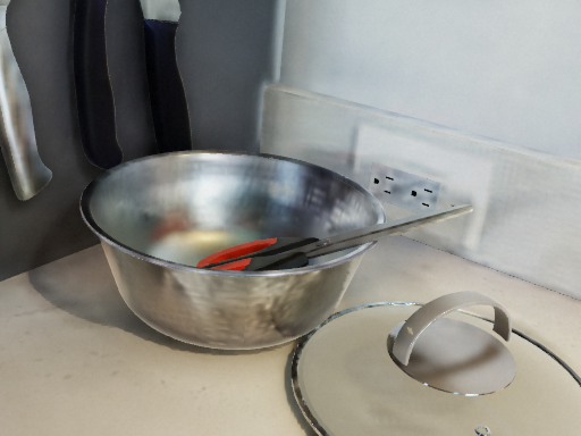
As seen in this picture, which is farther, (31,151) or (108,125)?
(108,125)

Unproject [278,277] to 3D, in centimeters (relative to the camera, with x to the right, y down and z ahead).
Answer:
(-0.6, 3.2, 36.0)

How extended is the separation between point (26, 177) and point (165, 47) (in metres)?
0.139

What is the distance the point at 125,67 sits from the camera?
490 millimetres

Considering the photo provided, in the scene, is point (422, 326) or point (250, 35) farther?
point (250, 35)

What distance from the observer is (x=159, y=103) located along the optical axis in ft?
1.641

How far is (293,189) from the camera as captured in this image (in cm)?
51.6

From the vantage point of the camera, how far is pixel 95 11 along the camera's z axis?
42.6cm

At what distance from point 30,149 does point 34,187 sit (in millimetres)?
27

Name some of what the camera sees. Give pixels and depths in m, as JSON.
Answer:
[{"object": "steel mixing bowl", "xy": [185, 215], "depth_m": 0.514}, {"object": "knife", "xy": [103, 156], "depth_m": 0.469}]

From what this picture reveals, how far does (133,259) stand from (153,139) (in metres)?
0.190

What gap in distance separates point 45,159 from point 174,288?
0.161 m

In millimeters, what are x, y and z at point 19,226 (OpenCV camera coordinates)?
(-187, 6, 459)

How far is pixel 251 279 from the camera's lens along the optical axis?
1.170ft

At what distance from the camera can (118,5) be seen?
0.468 m

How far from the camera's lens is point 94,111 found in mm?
450

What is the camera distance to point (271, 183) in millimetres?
521

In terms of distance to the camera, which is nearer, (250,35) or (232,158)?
(232,158)
